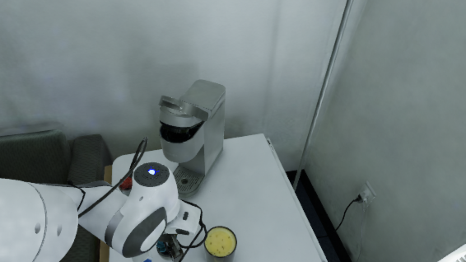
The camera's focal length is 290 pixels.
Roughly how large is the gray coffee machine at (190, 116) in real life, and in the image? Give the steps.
Real size ≈ 29.6 cm
Edge pixels: (189, 169), (192, 84)
Apparent size = √((192 - 189)² + (169 - 84)²) = 85 px
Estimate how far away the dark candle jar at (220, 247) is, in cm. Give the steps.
Real size ≈ 8.4 cm
Edge pixels: (204, 244), (235, 251)
Apparent size = √((235 - 204)² + (251 - 244)²) = 32 px
Depth = focal length × real size / apparent size = 290 × 8.4 / 32 = 76.1 cm
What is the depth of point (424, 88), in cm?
86.6
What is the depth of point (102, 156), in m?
1.25
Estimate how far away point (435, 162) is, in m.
0.87
